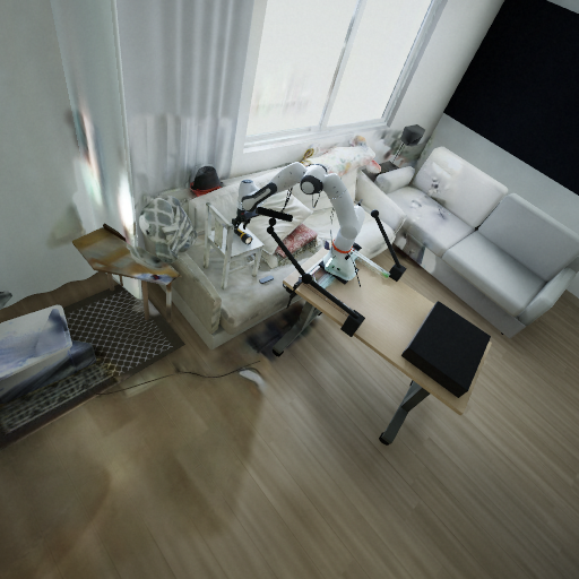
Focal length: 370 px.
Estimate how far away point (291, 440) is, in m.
2.364
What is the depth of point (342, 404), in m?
2.612
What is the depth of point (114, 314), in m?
2.628
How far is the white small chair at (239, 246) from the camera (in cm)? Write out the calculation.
True size ≈ 38.1 cm
Edge pixels: (204, 245), (262, 248)
Size in the image = sqrt((262 - 204)^2 + (248 - 245)^2) = 58 px
Distance from the camera = focal length * true size / size in the image = 370 * 38.1 / 58 = 243.1 cm
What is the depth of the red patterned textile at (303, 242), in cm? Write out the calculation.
True size ≈ 20.2 cm
Edge pixels: (294, 230), (309, 250)
Size in the image = sqrt((309 - 294)^2 + (250 - 230)^2) = 25 px
Distance from the camera = focal length * true size / size in the image = 370 * 20.2 / 25 = 299.0 cm
